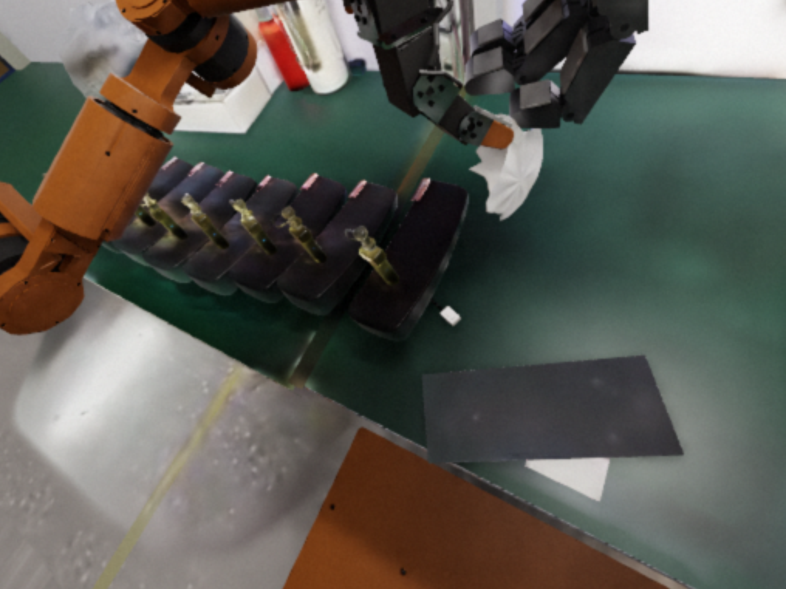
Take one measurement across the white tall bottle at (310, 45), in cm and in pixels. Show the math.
Actual size ≈ 8.1 cm
Opposite edges: (294, 52), (338, 36)
Size in the image = sqrt((338 - 294)^2 + (52 - 36)^2) = 47 px
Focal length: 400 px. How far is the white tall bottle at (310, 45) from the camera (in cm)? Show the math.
Depth = focal length * actual size / size in the image = 400 * 8.1 / 47 = 68.9 cm
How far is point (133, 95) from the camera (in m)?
0.327
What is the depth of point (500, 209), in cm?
35.1
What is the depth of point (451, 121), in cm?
26.0
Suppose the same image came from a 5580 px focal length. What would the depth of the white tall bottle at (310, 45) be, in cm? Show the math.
Depth = focal length * actual size / size in the image = 5580 * 8.1 / 47 = 961.7 cm
